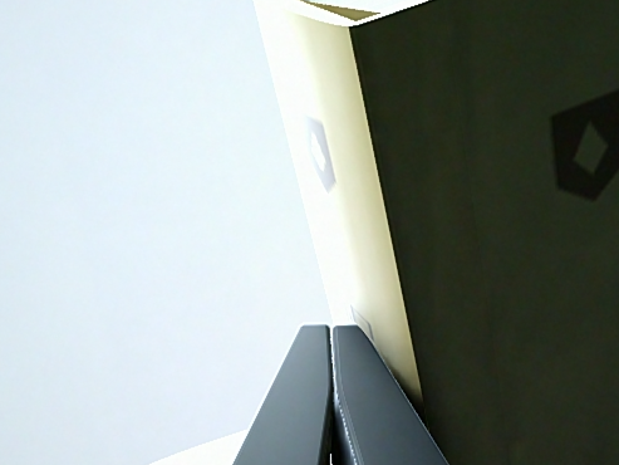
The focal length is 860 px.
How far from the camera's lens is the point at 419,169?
93 mm

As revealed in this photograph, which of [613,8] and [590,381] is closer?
[613,8]

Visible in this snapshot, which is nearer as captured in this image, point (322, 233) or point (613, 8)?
point (613, 8)

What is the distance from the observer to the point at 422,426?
0.326 ft

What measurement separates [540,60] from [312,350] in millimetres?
45

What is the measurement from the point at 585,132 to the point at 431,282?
0.025 metres

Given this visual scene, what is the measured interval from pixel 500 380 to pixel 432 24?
4.7 cm

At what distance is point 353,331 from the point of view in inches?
4.55

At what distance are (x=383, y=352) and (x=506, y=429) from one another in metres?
0.019

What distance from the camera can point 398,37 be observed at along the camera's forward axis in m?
0.086

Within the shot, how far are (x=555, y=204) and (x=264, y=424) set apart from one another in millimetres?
43

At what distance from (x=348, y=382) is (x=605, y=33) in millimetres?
50

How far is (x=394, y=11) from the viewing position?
85 millimetres

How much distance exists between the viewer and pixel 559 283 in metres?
0.107

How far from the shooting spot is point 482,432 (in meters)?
0.111

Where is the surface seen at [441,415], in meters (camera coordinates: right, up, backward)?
(0.016, -0.023, -0.108)

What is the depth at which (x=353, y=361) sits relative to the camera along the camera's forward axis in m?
0.110

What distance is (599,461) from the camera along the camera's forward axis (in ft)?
0.402

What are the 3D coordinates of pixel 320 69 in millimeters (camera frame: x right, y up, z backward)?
(1, 18, -93)

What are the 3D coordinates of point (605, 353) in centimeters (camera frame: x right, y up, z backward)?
(3.9, -1.6, -11.5)
